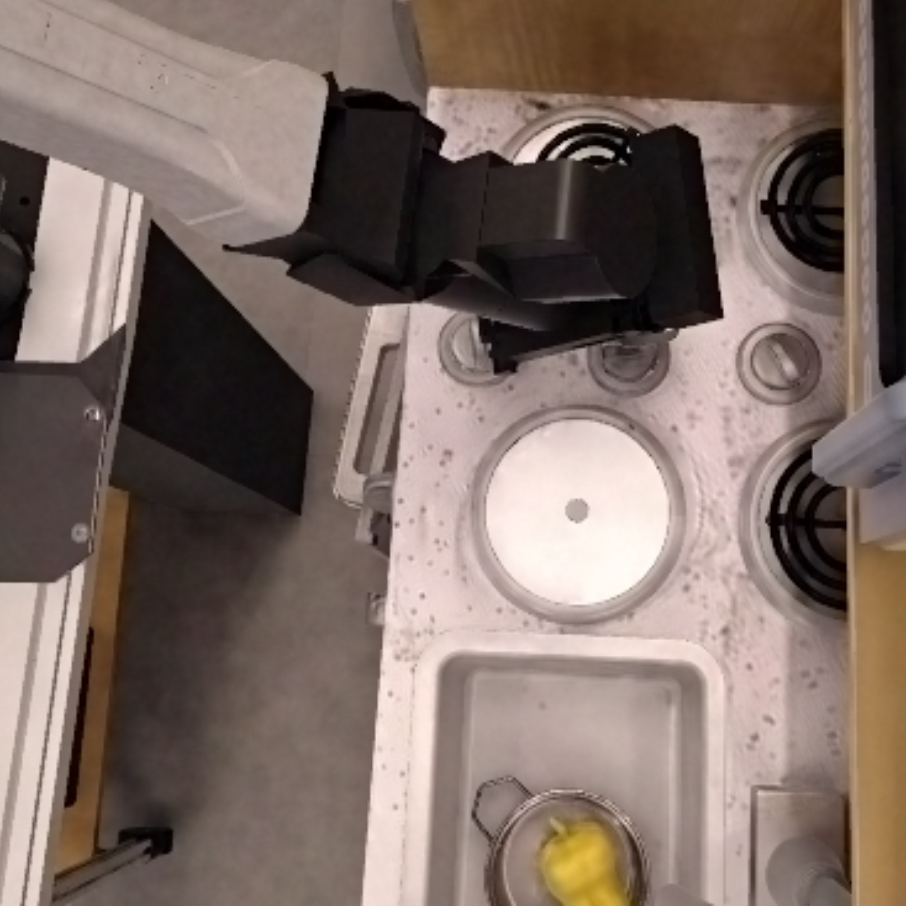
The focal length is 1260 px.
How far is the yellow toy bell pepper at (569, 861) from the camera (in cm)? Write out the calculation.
Physical span ≈ 4.4 cm
Edges: (540, 861), (614, 861)
Span in the image = 614 - 540 = 74 px
Distance = focal length * physical span / span in the image = 1260 * 4.4 / 74 = 74.9 cm
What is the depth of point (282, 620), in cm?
135.8
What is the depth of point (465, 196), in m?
0.528
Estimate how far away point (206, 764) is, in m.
1.321
